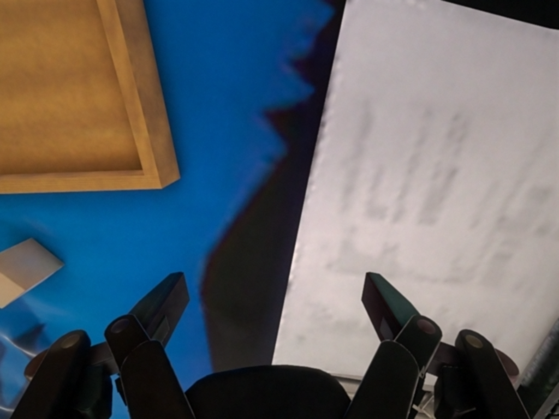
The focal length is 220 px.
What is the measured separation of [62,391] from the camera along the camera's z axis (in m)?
0.06

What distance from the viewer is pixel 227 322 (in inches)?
7.78

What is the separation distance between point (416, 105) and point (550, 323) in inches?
9.44

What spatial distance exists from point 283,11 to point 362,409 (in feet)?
0.54

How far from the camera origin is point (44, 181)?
0.12m

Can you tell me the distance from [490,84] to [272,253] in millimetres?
173

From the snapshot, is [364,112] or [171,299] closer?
[171,299]

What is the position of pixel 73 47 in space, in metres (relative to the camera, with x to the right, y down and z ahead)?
(-0.109, -0.086, 0.115)

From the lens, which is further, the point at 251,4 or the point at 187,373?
the point at 187,373

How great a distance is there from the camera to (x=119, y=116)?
0.418 feet

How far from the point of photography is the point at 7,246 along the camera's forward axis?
17.2 centimetres

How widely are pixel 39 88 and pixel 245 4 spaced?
125 millimetres

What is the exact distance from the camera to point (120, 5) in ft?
0.32

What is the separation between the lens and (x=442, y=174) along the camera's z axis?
14.5 centimetres

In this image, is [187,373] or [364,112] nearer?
[364,112]

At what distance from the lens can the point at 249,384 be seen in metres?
0.05

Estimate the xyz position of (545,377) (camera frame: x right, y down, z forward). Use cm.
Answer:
(25.0, 15.8, 20.4)
